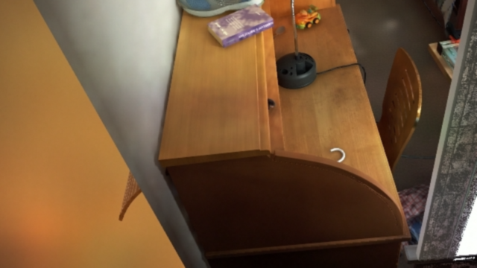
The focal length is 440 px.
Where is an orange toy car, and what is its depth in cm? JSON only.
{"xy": [303, 17], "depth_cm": 196.0}
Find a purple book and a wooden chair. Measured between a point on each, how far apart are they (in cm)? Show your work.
Purple book: at (253, 18), depth ≈ 127.1 cm
Wooden chair: at (393, 132), depth ≈ 173.1 cm
Difference across the image ≈ 65.0 cm
Depth difference = 173.1 − 127.1 = 46.0 cm
Total distance = √(difference across the image² + depth difference²) = √(65.0² + 46.0²) = 79.6 cm
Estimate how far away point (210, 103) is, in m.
1.09
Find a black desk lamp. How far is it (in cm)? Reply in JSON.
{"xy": [300, 71], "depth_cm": 172.8}
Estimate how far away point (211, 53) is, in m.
1.23
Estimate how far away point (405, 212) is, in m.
2.04
